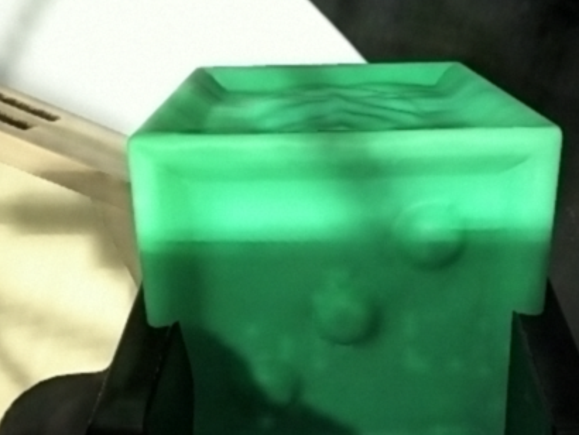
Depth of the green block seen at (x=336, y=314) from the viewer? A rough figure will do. 9 centimeters.
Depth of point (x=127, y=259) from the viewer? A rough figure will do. 20 centimeters.
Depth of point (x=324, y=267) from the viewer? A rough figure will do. 9 centimeters.
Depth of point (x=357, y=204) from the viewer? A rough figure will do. 8 centimeters.
